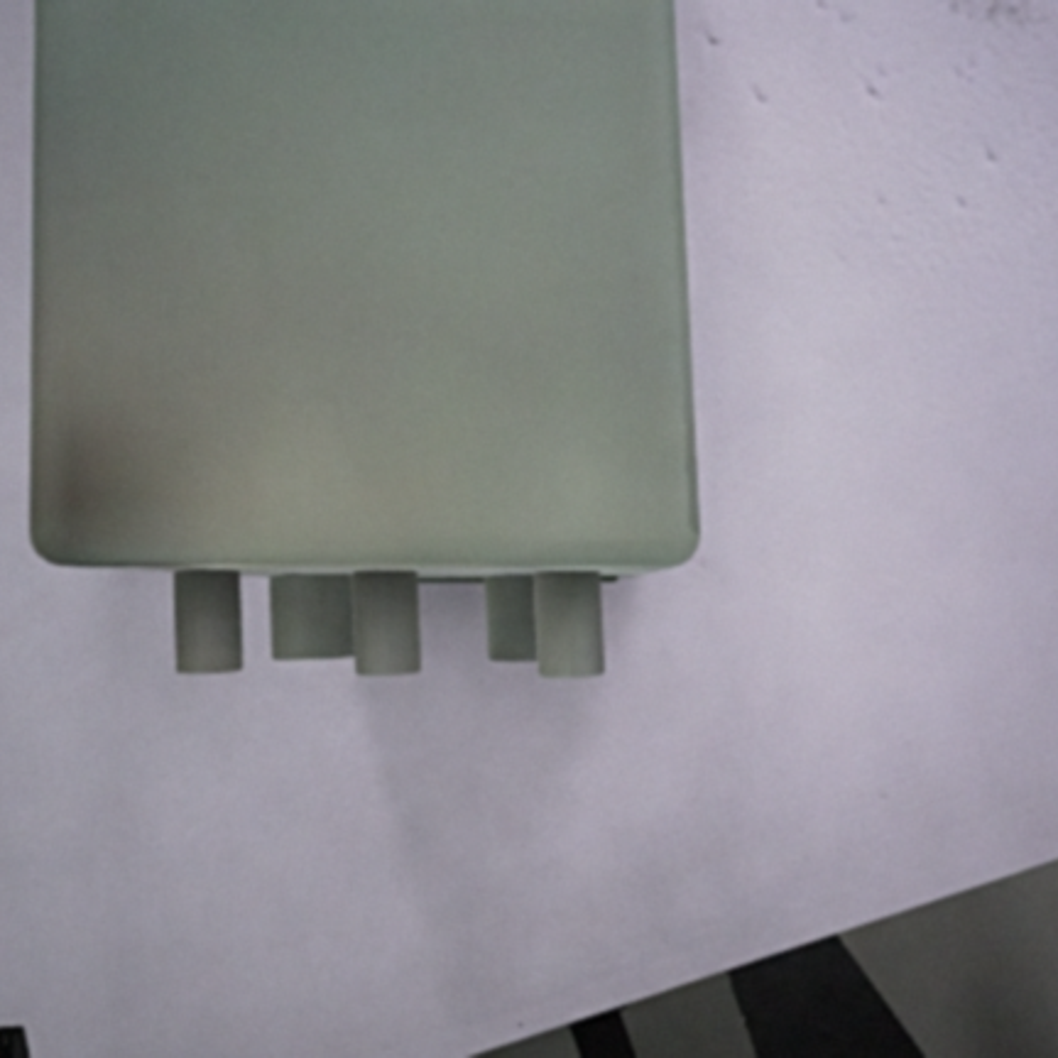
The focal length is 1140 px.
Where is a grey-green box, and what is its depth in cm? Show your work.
Position in the image: (292, 363)
Opposite edges: (29, 339), (690, 339)
Apparent size = 690 − 29 = 661 px
Physical size ≈ 8.0 cm
Distance from the camera = focal length × physical size / apparent size = 1140 × 8.0 / 661 = 13.8 cm
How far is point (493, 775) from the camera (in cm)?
28.6
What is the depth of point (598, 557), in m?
0.13
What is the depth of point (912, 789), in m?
0.28
